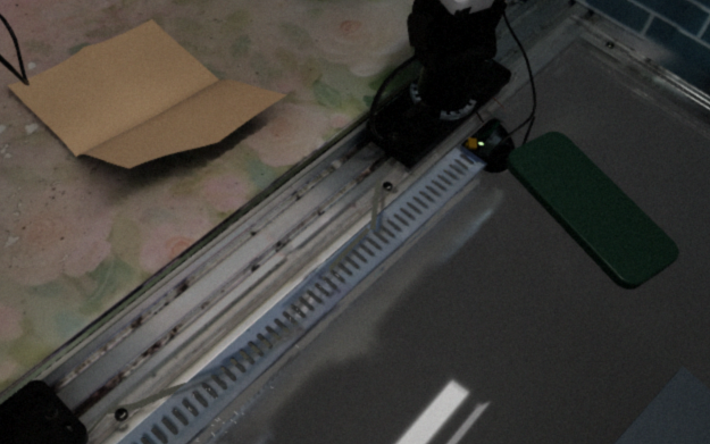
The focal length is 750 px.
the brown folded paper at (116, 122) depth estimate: 799 mm
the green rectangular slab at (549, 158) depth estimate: 839 mm
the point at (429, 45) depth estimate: 759 mm
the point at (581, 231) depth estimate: 786 mm
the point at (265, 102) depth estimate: 771 mm
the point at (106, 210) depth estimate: 741 mm
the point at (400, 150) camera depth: 801 mm
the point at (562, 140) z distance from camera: 858 mm
